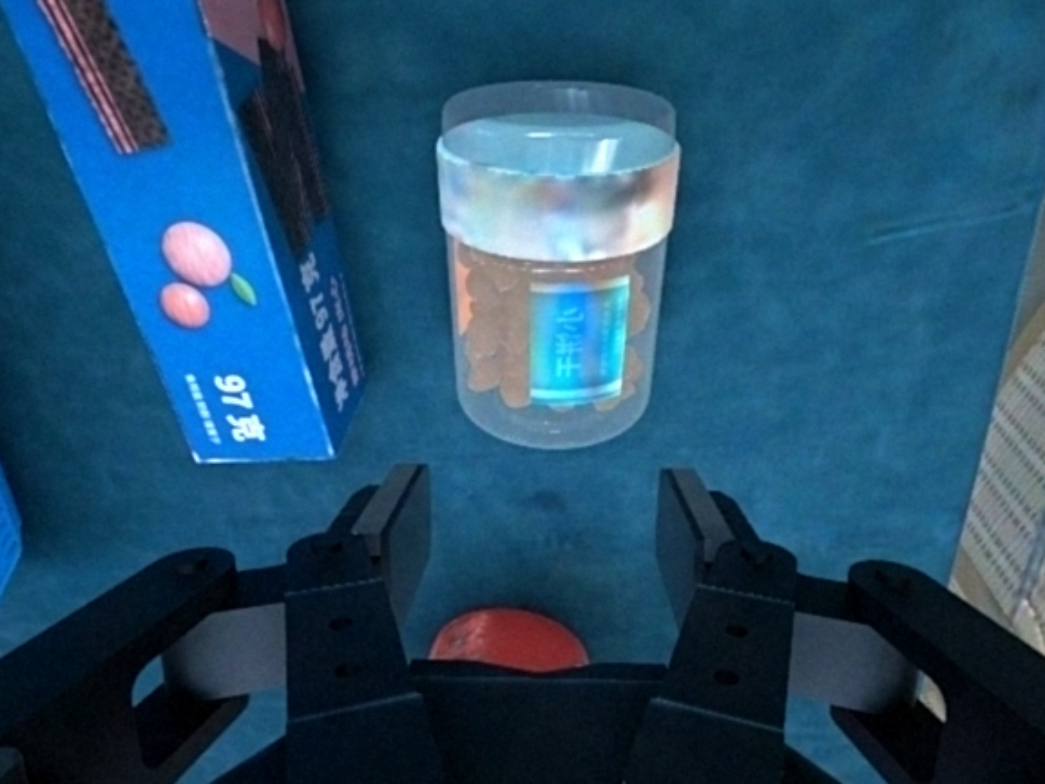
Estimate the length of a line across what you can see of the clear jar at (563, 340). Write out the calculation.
True size: about 6.2 cm
Edges: (452, 338), (655, 342)
Apparent size = sqrt((655 - 452)^2 + (342 - 338)^2) = 203 px
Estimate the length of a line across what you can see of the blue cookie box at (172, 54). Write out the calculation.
True size: about 7.1 cm
Edges: (45, 109), (285, 7)
Apparent size = sqrt((285 - 45)^2 + (109 - 7)^2) = 261 px
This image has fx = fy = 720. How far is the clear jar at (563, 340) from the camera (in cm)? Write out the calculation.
Depth = focal length * true size / apparent size = 720 * 6.2 / 203 = 22.0 cm
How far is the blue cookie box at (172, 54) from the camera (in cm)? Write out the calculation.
Depth = focal length * true size / apparent size = 720 * 7.1 / 261 = 19.6 cm
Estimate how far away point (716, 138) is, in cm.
23.0
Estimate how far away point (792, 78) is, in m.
0.219
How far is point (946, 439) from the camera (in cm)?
28.8
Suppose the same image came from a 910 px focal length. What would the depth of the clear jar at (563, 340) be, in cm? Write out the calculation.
Depth = focal length * true size / apparent size = 910 * 6.2 / 203 = 27.8 cm
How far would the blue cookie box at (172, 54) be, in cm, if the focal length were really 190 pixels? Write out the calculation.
Depth = focal length * true size / apparent size = 190 * 7.1 / 261 = 5.2 cm
